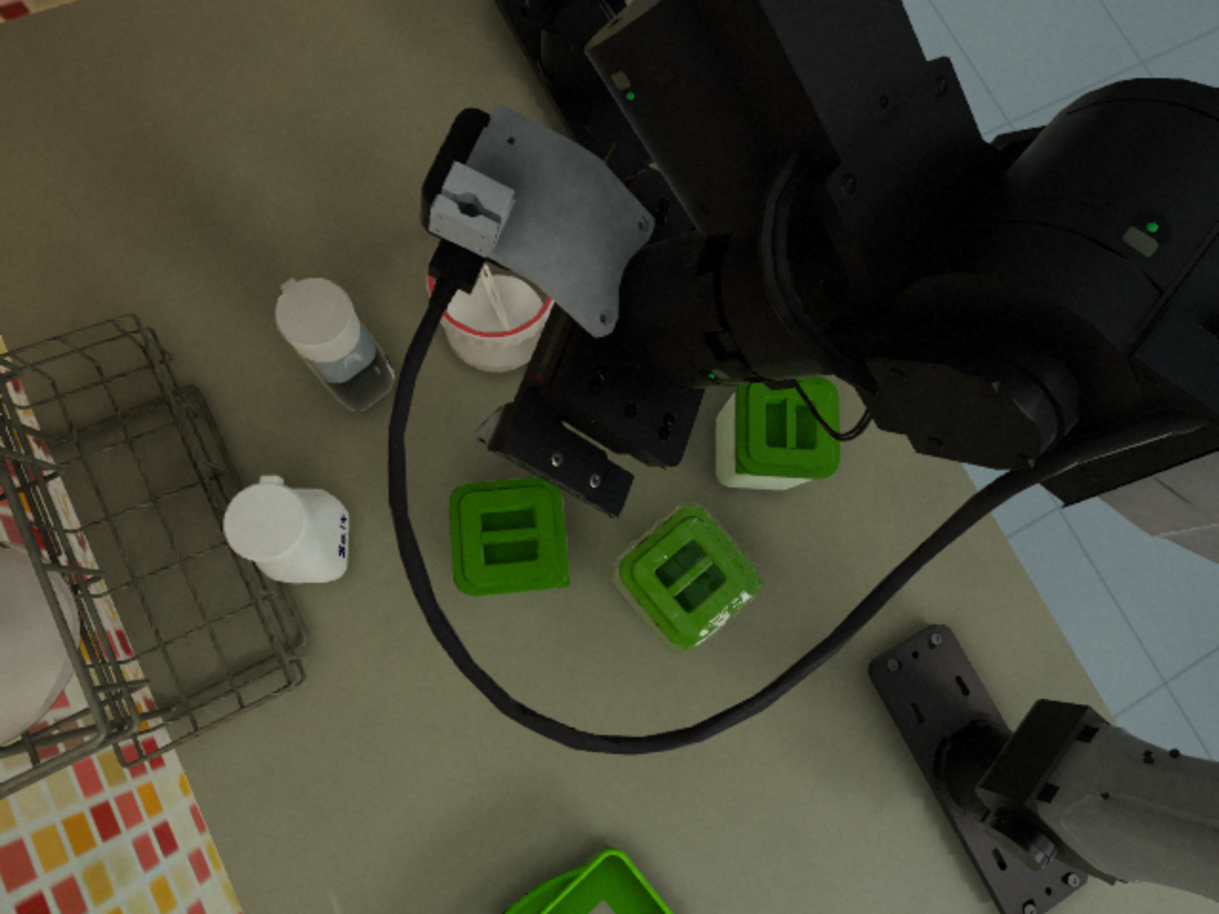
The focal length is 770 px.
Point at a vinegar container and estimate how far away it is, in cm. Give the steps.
Position in the image: (696, 579)
Edges: (647, 530), (725, 624)
Span in pixels = √((725 − 647)² + (624 − 530)²) = 122 px
Real span ≈ 7.6 cm
Distance from the camera = focal length × real span / span in pixels = 770 × 7.6 / 122 = 48.0 cm
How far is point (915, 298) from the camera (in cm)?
17.0
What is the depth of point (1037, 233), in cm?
15.3
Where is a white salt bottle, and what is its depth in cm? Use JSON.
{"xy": [326, 545], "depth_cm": 48.2}
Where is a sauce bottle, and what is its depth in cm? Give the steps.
Position in the image: (366, 358)
Edges: (323, 382), (375, 340)
Span in pixels = √((375 − 323)² + (382 − 340)²) = 67 px
Real span ≈ 4.3 cm
Distance from the camera = focal length × real span / span in pixels = 770 × 4.3 / 67 = 49.4 cm
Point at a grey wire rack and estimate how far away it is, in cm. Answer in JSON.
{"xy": [92, 694], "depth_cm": 24.8}
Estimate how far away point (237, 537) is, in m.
0.427
